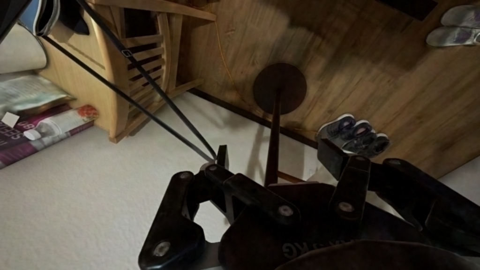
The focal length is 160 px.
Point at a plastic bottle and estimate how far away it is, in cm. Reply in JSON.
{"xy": [82, 116], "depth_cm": 63.9}
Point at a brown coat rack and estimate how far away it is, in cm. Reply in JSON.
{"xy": [286, 95], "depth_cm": 122.1}
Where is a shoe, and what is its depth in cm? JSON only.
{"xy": [442, 33], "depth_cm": 85.2}
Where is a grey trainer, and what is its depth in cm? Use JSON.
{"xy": [344, 126], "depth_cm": 123.3}
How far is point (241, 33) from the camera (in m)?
1.09
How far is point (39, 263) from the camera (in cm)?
39.3
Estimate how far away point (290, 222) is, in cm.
6.4
